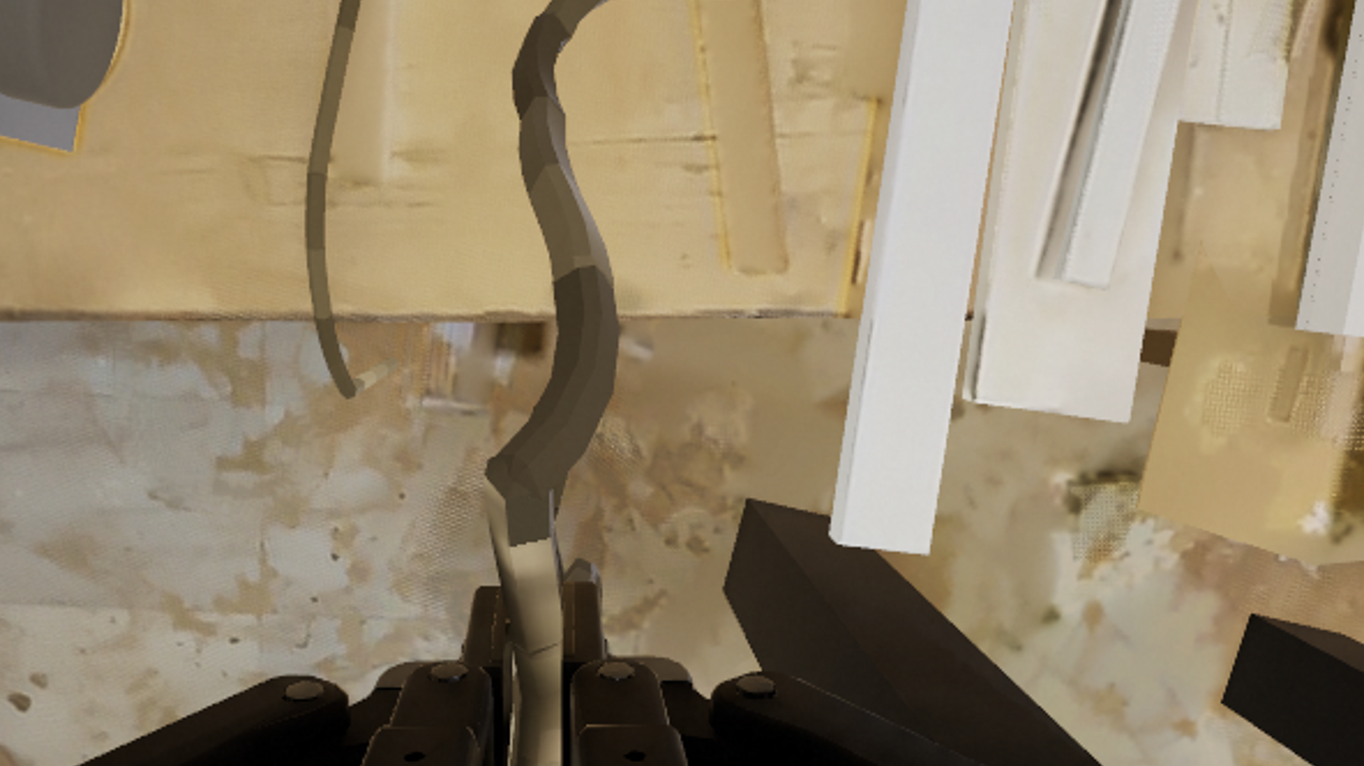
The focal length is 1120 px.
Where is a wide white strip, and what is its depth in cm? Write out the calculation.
Location: (901, 335)
Edges: (888, 135), (989, 151)
Apparent size = √((989 − 888)² + (151 − 135)²) = 102 px
Real size ≈ 5.2 cm
Depth = focal length × real size / apparent size = 1120 × 5.2 / 102 = 57.1 cm
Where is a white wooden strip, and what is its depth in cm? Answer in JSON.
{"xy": [1339, 301], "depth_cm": 57.8}
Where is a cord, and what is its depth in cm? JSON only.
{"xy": [545, 457], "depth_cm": 16.0}
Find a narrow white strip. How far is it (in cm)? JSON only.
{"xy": [1122, 158], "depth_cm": 58.6}
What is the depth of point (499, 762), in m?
0.162
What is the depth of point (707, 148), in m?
0.605
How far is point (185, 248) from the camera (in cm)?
61.0
